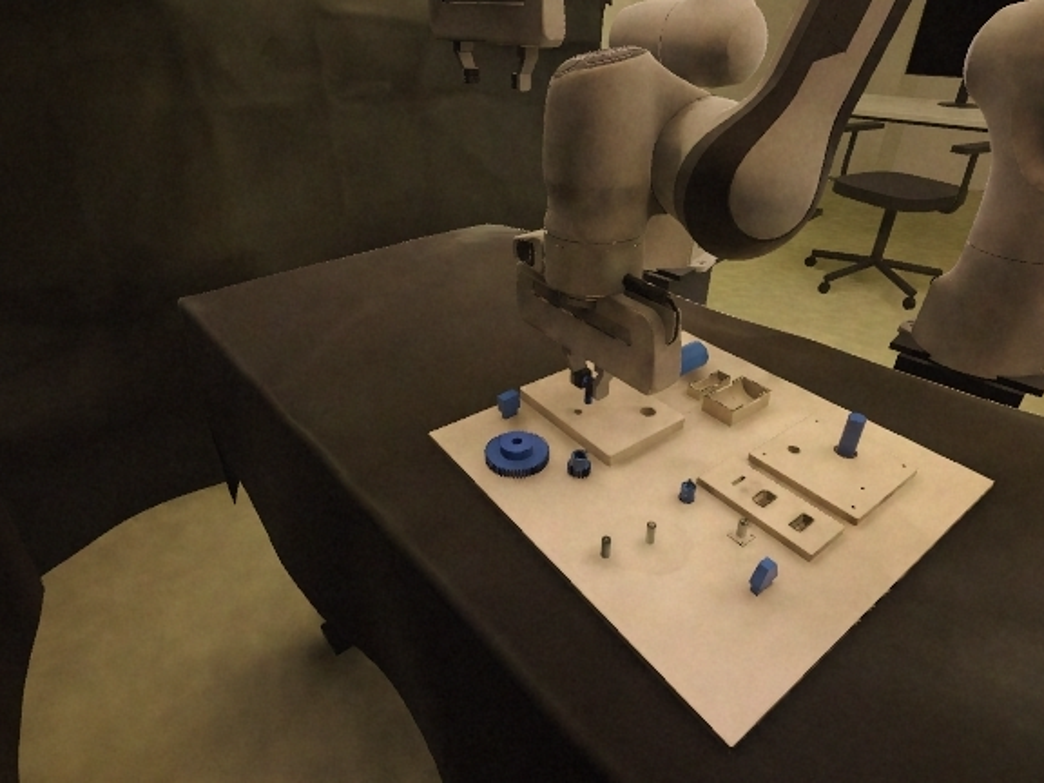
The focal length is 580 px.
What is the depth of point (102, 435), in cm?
140.2
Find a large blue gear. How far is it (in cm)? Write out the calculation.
Position in the image: (515, 463)
Opposite edges: (483, 454), (548, 454)
Apparent size = 548 - 483 = 65 px
Actual size ~ 6.2 cm
Distance from the camera = focal length * actual size / apparent size = 580 * 6.2 / 65 = 55.3 cm
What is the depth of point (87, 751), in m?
1.041
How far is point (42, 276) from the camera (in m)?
1.229
